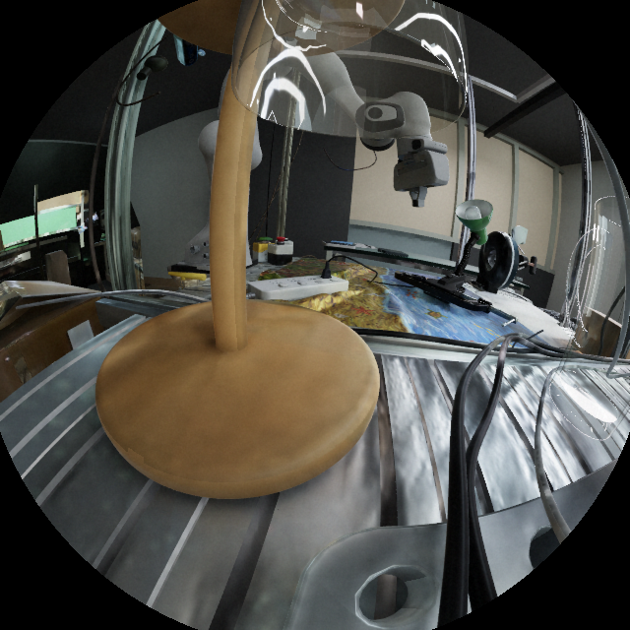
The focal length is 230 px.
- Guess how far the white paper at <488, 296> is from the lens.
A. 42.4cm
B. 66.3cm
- B
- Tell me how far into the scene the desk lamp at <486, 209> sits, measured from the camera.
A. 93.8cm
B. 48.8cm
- B
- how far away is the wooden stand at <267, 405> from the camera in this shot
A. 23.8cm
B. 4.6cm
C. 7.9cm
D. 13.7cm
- C
